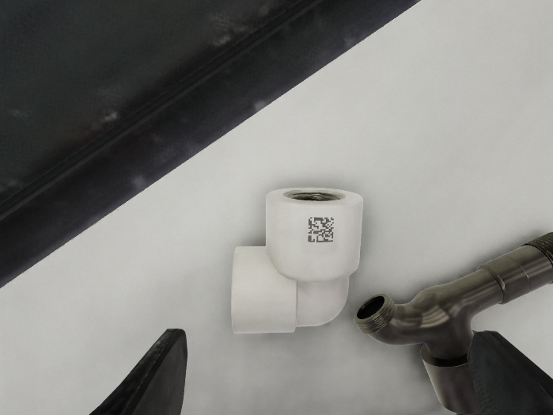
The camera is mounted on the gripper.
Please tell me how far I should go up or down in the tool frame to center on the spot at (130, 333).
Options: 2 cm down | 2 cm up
2 cm down

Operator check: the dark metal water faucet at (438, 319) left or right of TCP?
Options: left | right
right

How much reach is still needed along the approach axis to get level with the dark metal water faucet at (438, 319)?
4 cm.

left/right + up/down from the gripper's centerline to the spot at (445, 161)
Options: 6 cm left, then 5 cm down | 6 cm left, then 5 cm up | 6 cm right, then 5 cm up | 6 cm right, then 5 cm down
6 cm right, then 5 cm up

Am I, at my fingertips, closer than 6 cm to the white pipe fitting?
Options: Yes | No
Yes

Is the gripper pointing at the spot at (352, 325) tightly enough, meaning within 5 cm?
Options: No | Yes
Yes

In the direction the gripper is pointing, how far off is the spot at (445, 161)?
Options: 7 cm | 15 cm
7 cm

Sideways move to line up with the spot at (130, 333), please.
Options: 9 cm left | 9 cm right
9 cm left

